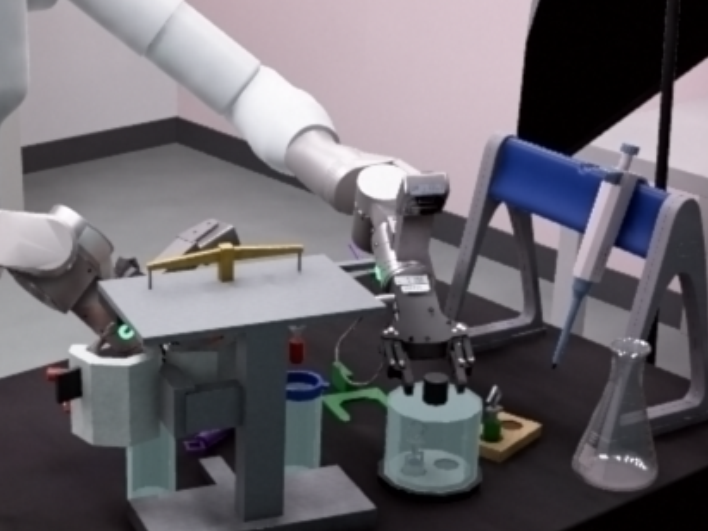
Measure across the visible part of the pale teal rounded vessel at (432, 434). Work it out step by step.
Actual span ≈ 11.7 cm
Endpoints: (429, 490), (436, 372)
Span in pixels = √((436 - 429)² + (490 - 372)²) = 118 px
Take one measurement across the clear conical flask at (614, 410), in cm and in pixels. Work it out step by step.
Actual span ≈ 15.1 cm
Endpoints: (614, 339), (614, 490)
Span in pixels = 490 - 339 = 151 px
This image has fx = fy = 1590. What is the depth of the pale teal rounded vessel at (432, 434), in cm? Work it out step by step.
Depth = focal length × actual span / span in pixels = 1590 × 11.7 / 118 = 157.7 cm
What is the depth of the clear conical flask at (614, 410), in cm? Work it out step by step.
Depth = focal length × actual span / span in pixels = 1590 × 15.1 / 151 = 159.0 cm
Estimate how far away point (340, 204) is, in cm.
180.0
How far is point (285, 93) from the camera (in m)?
1.92
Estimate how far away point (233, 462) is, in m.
1.65
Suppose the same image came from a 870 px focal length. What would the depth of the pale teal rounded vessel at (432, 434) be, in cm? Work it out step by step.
Depth = focal length × actual span / span in pixels = 870 × 11.7 / 118 = 86.3 cm
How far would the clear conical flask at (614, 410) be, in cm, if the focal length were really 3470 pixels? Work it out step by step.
Depth = focal length × actual span / span in pixels = 3470 × 15.1 / 151 = 347.0 cm
